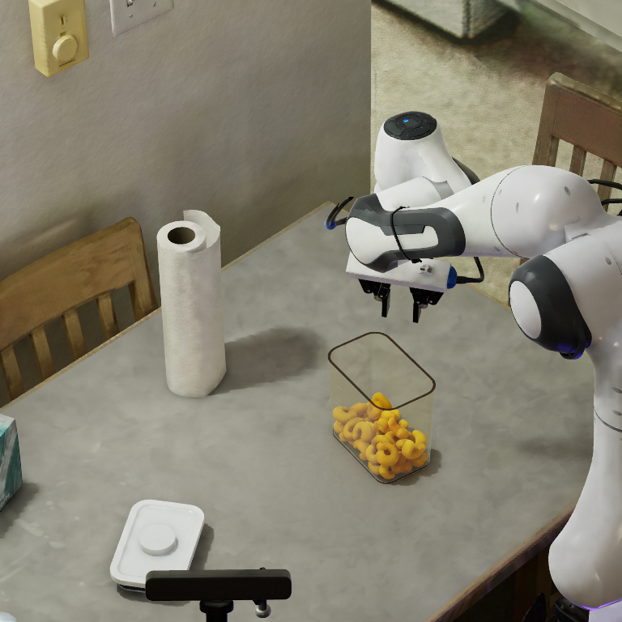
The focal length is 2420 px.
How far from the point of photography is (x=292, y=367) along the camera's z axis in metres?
3.676

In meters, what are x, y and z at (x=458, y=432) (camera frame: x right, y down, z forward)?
(0.218, 0.179, 3.560)

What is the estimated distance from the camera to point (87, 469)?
3511 mm

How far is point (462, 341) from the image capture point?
12.193 feet

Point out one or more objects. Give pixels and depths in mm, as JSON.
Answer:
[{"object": "clear container", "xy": [409, 430], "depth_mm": 3425}, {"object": "chair", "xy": [103, 252], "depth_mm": 3718}, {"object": "white paper towel roll", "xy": [186, 342], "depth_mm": 3557}, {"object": "white lid", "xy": [164, 537], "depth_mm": 3346}]

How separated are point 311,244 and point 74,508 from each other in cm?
68.6

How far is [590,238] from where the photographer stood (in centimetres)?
272.8

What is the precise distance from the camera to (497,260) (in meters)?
5.059

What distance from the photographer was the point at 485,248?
287.4cm

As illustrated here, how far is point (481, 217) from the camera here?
2.853 meters

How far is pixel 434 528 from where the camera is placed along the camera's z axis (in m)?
3.411

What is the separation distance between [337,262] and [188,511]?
0.628m

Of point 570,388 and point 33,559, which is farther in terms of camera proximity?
point 570,388

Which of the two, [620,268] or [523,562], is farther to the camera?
[523,562]

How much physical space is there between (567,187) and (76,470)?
3.458ft

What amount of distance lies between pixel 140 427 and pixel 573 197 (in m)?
1.039

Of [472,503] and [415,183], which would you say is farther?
[472,503]

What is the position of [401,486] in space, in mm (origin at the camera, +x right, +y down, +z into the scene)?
(130, 252, 3476)
